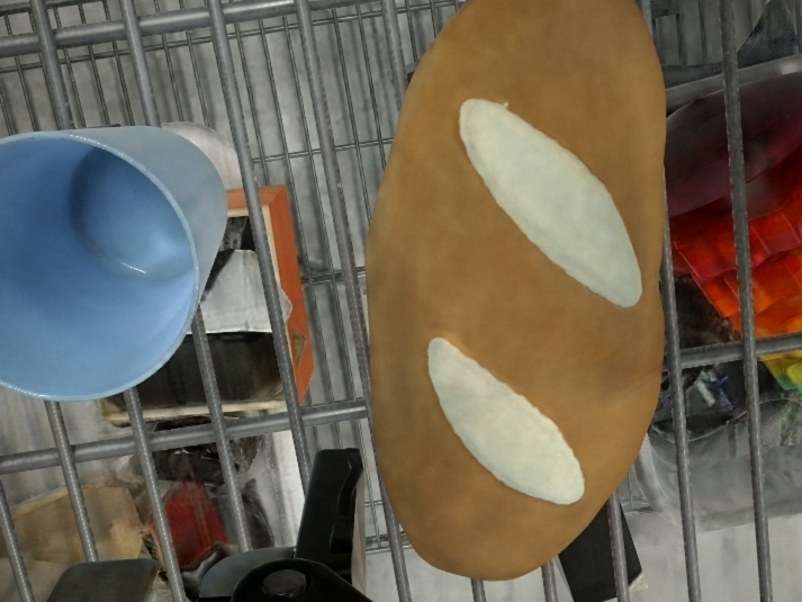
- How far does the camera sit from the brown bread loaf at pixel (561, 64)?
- 185 mm
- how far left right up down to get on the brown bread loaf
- left: 2 mm, up: 67 mm
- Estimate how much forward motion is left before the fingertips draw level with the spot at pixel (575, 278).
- 28 mm
